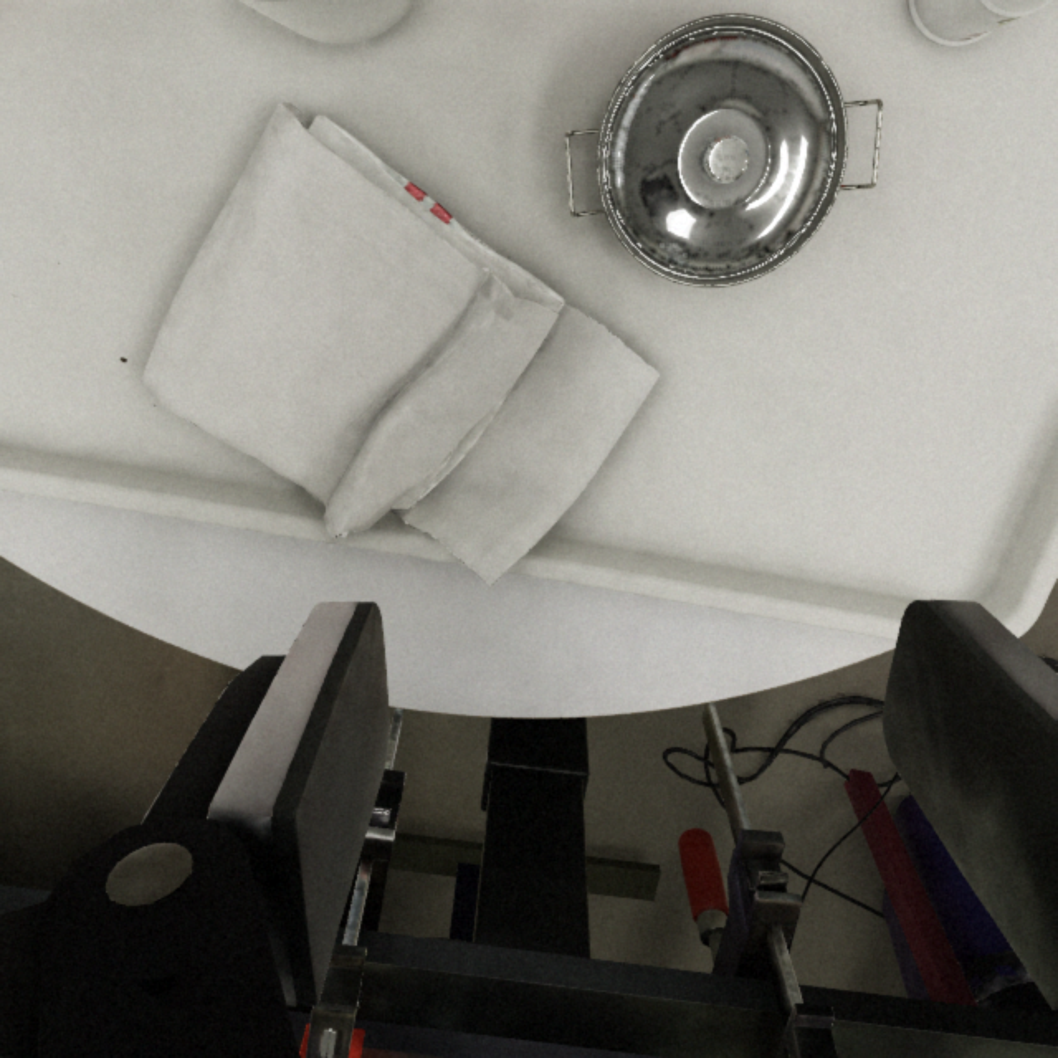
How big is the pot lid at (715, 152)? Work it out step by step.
Actual size ~ 9.4 cm
Endpoints: (601, 152), (838, 152)
Size in the image = 838 - 601 = 237 px
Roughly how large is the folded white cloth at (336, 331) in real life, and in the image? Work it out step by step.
Actual size ~ 20.5 cm
Endpoints: (208, 234), (569, 507)
Size in the image = sqrt((569 - 208)**2 + (507 - 234)**2) = 453 px
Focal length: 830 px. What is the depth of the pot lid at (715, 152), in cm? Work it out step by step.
Depth = focal length * actual size / size in the image = 830 * 9.4 / 237 = 32.9 cm
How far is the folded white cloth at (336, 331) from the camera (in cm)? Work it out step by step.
Depth = focal length * actual size / size in the image = 830 * 20.5 / 453 = 37.6 cm
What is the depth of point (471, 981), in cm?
37.5
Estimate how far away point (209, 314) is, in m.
0.37
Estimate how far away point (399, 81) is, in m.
0.35
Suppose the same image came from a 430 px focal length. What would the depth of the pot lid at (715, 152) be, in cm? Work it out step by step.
Depth = focal length * actual size / size in the image = 430 * 9.4 / 237 = 17.1 cm
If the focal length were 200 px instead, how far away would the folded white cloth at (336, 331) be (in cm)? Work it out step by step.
Depth = focal length * actual size / size in the image = 200 * 20.5 / 453 = 9.1 cm
